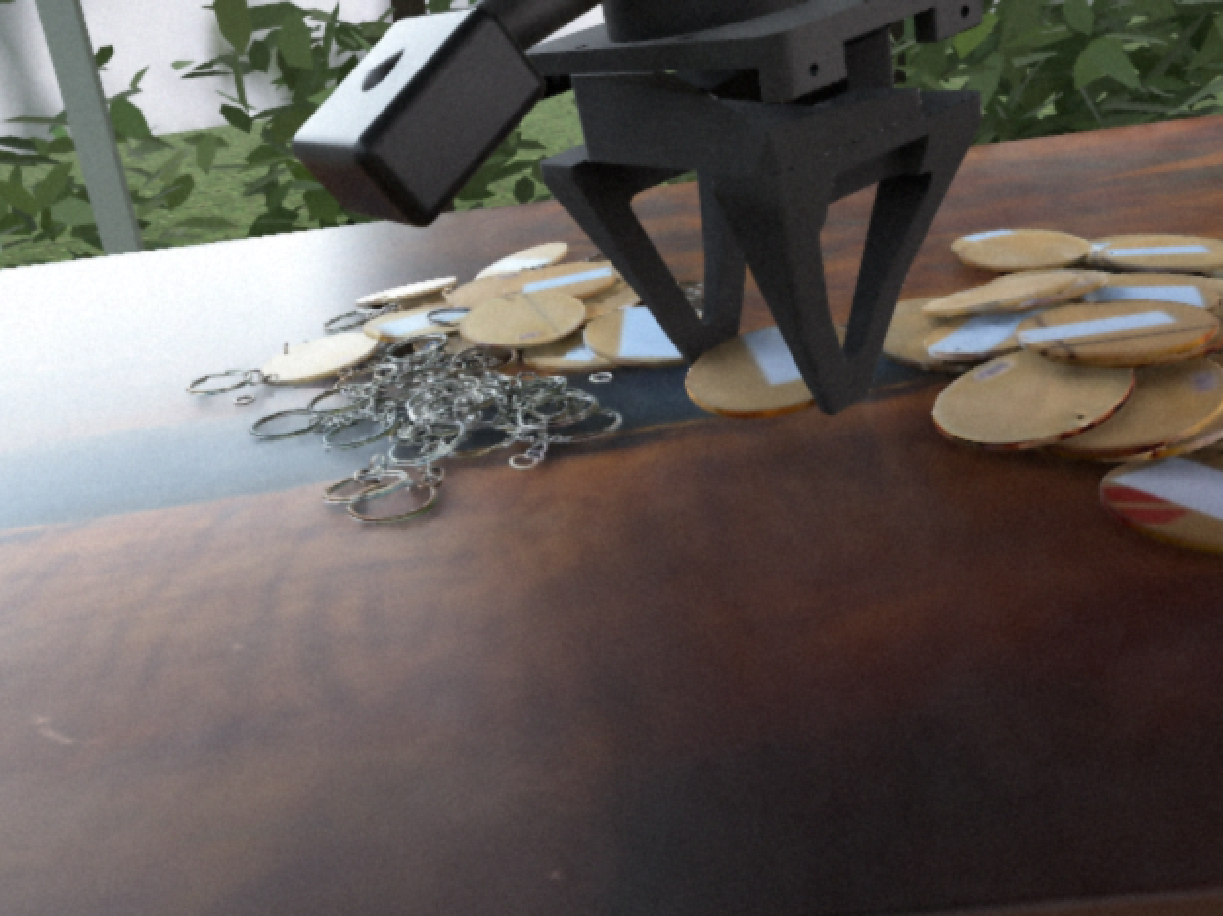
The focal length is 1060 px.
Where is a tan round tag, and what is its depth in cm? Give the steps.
Position in the image: (1065, 410)
Edges: (937, 400), (1129, 400)
Span in pixels = 1129 - 937 = 192 px
Real span: about 5.0 cm
Distance from the camera = focal length * real span / span in pixels = 1060 * 5.0 / 192 = 27.6 cm
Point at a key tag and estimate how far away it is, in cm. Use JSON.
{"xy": [314, 355], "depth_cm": 44.1}
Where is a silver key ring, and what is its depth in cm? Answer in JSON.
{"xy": [378, 474], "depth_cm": 32.2}
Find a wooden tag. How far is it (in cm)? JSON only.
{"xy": [1212, 251], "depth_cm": 41.8}
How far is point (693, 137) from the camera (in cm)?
24.0
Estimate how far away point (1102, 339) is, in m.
0.293
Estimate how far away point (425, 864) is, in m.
0.173
